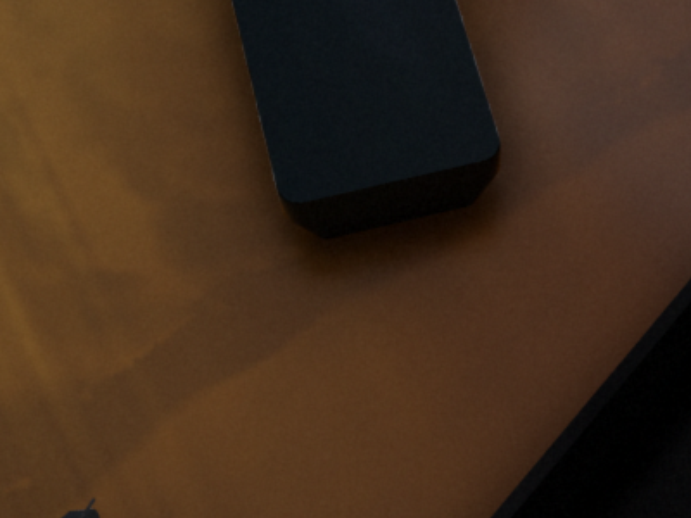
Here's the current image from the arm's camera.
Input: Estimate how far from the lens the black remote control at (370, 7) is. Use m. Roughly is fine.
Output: The depth is 0.25 m.
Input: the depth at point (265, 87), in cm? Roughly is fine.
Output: Around 24 cm.
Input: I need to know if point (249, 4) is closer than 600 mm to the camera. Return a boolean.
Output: True
